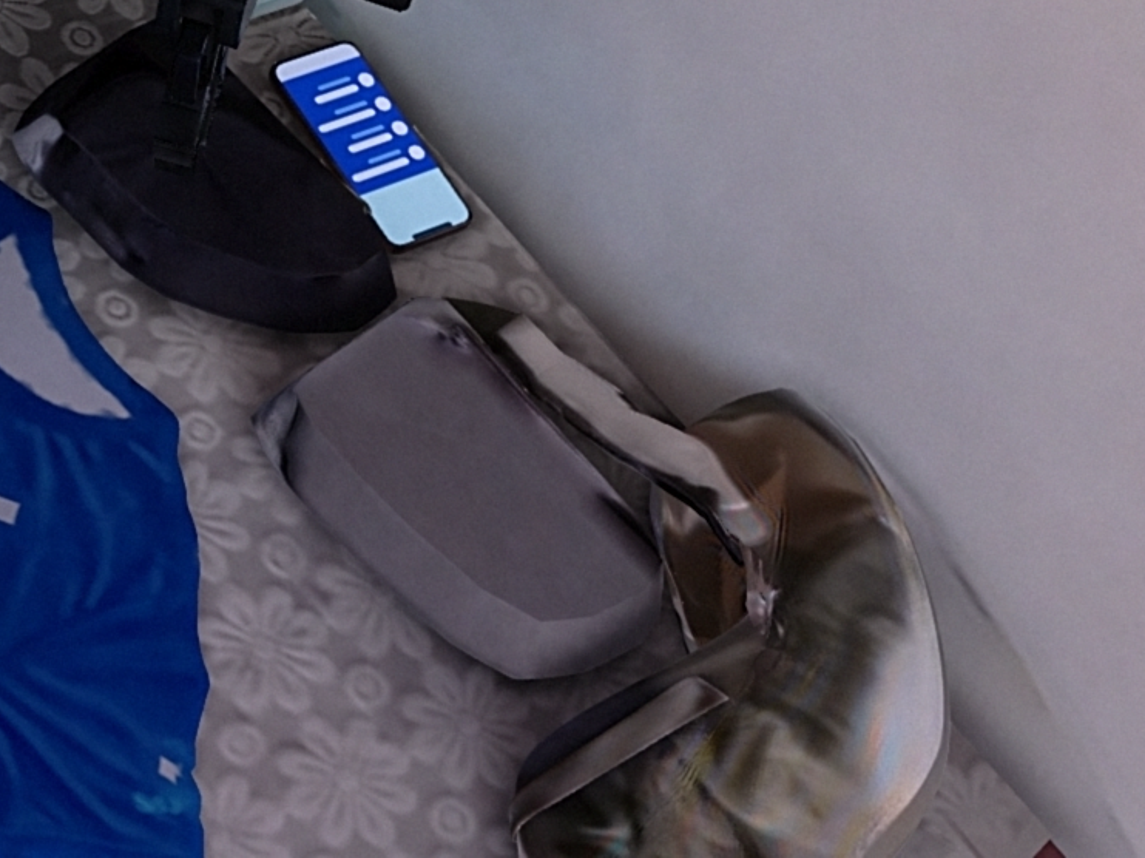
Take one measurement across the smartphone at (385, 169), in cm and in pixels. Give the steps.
Actual span ≈ 17.0 cm
Opposite edges: (304, 52), (436, 242)
Span in the image = √((436 − 304)² + (242 − 52)²) = 231 px
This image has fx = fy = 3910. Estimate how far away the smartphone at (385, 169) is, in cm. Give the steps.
Depth = focal length × actual span / span in the image = 3910 × 17.0 / 231 = 287.7 cm
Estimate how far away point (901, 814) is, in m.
2.430
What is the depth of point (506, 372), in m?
2.573
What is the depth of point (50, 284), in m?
2.563
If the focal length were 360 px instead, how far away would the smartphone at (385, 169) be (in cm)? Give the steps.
Depth = focal length × actual span / span in the image = 360 × 17.0 / 231 = 26.5 cm
